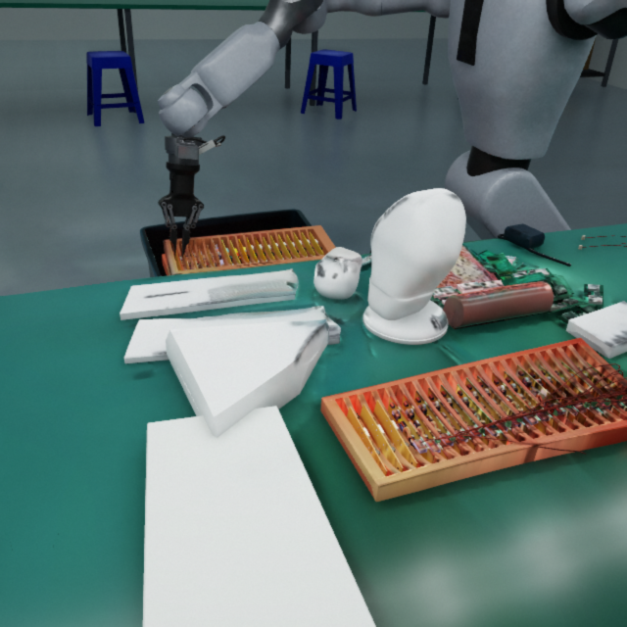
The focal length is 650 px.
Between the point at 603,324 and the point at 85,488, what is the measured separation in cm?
72.5

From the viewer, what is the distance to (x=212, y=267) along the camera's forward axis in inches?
53.66

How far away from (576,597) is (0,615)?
0.486 metres

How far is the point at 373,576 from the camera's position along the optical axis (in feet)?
1.878

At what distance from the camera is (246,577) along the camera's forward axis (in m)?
0.528

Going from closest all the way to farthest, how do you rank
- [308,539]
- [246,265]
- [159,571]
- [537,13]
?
[159,571] < [308,539] < [537,13] < [246,265]

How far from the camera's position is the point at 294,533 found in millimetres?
569

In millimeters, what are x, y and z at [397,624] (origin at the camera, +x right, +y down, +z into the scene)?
(69, 257, 533)

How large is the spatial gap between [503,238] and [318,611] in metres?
0.898

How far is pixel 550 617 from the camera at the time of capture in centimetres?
54.5

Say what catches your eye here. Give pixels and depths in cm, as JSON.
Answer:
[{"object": "reddish sheet", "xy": [457, 306], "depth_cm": 92.7}, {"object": "orange slotted tray", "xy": [576, 357], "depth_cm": 83.3}]

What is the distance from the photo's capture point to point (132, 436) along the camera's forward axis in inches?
28.19

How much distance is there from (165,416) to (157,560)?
0.756ft

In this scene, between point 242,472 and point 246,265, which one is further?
point 246,265

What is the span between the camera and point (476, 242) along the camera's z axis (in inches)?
48.04

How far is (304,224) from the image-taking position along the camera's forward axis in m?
1.670

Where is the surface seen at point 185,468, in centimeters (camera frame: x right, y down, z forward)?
(-12.5, 15.2, 63.1)

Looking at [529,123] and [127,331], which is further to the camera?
[529,123]
